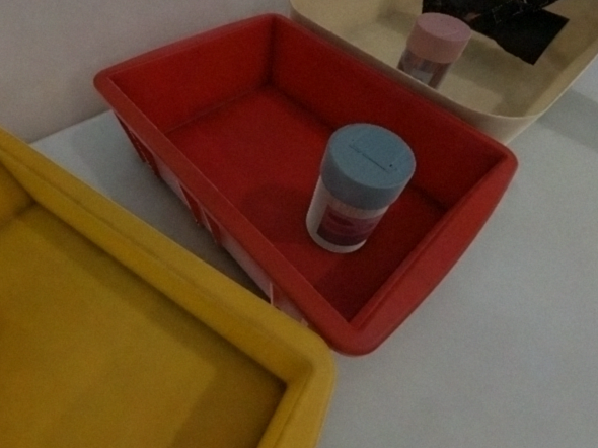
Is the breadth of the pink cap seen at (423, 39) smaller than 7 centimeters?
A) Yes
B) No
A) Yes
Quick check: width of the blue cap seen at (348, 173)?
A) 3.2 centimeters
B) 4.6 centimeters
B) 4.6 centimeters
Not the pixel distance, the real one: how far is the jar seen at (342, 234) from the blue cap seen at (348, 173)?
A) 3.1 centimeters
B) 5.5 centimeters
B) 5.5 centimeters
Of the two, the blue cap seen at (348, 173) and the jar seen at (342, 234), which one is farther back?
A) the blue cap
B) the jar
B) the jar
